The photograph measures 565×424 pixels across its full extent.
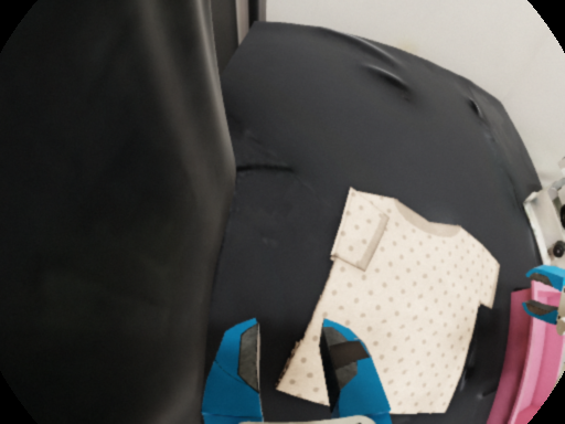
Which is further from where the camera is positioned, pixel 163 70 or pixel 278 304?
pixel 278 304

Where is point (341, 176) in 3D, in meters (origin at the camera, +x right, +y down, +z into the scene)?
(0.103, -0.062, 0.376)

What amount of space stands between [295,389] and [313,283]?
6.18 inches

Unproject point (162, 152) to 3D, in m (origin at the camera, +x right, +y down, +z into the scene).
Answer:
(-0.073, -0.036, 0.120)

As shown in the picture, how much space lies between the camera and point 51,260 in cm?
5.1

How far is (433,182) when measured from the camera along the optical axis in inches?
15.26

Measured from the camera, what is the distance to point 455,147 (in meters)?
0.440

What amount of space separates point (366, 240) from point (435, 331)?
8.07 inches

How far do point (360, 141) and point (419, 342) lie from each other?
0.382 meters

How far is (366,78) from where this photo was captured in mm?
511

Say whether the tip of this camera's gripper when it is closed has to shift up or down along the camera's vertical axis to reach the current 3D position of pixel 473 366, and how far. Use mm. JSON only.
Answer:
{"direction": "down", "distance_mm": 205}

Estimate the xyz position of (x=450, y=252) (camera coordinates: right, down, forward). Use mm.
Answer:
(311, 74, 326)

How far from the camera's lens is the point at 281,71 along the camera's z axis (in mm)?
495

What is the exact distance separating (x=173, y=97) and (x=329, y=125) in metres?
0.361

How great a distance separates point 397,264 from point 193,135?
0.330m

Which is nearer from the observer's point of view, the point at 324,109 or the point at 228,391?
the point at 228,391

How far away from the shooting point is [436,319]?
27.9cm

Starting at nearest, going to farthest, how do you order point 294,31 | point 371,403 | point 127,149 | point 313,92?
point 371,403 → point 127,149 → point 313,92 → point 294,31

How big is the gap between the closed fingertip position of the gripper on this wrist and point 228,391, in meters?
0.089

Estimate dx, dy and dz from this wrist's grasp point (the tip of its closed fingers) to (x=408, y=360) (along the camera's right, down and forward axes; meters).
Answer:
(0.188, 0.136, 0.087)

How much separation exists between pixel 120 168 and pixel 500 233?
0.664 meters

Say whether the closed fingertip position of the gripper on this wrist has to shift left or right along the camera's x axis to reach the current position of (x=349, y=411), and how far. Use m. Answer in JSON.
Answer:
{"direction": "right", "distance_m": 0.023}

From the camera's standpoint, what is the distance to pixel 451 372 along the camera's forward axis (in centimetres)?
23.5

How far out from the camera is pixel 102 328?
0.078 meters

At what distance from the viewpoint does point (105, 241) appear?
88 millimetres

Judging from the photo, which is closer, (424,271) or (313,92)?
(424,271)

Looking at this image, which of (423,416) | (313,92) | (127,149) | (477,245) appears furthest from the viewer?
(313,92)
